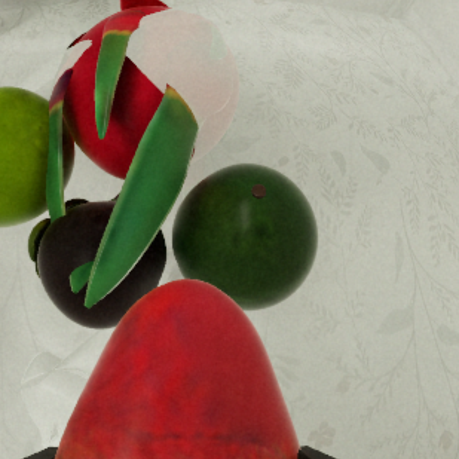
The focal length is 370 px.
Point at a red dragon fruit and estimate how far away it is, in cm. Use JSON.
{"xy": [98, 82], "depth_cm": 14.2}
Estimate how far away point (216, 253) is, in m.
0.15
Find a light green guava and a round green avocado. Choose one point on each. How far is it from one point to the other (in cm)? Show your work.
Light green guava: pixel (6, 190), depth ≈ 15.7 cm
Round green avocado: pixel (268, 257), depth ≈ 14.5 cm
Difference across the image ≈ 11.9 cm
Depth difference = 15.7 - 14.5 = 1.2 cm
Total distance = sqrt(difference across the image^2 + depth difference^2) = sqrt(11.9^2 + 1.2^2) = 12.0 cm
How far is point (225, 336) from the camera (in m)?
0.07
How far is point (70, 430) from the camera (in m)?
0.06
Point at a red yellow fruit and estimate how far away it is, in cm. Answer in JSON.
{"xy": [183, 438], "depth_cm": 5.3}
